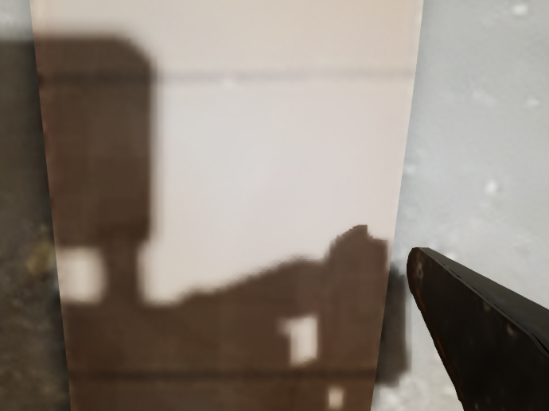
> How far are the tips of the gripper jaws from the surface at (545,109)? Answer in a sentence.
The distance from the fingertips to the surface at (545,109) is 8.5 centimetres.
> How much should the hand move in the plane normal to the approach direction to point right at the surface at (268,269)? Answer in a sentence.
The in-plane displacement from the gripper axis to the surface at (268,269) amounts to 1.9 centimetres right and 1.2 centimetres down.
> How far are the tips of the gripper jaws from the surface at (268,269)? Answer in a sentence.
The distance from the fingertips to the surface at (268,269) is 2.5 centimetres.
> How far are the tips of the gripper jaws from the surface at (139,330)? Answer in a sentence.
The distance from the fingertips to the surface at (139,330) is 2.7 centimetres.
